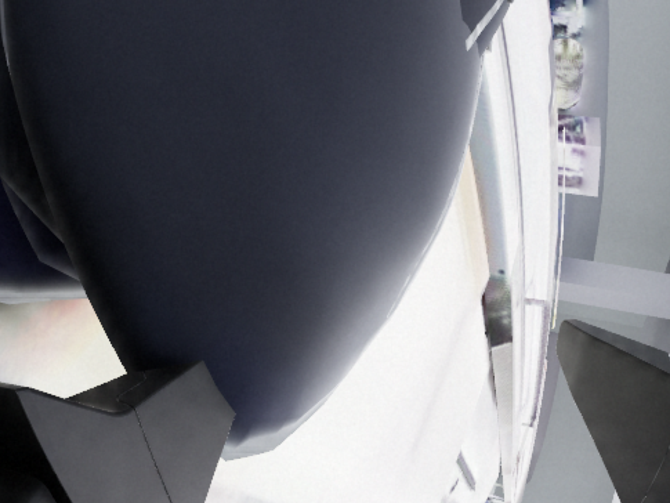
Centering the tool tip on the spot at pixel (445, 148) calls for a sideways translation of 0.7 inches right.
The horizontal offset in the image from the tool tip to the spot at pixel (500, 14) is 2.1 inches right.
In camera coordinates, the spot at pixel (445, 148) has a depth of 5.8 inches.
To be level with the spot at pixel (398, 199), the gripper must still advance 1.1 inches.
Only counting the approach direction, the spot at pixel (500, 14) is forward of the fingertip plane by 4.1 inches.
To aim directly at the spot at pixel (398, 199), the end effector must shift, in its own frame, up.
